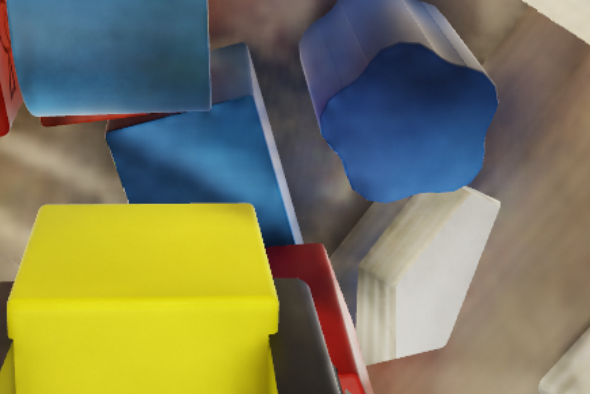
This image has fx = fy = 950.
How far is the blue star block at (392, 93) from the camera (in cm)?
17.2
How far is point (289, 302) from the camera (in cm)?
11.4
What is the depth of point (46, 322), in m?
0.10
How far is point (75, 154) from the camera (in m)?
0.21
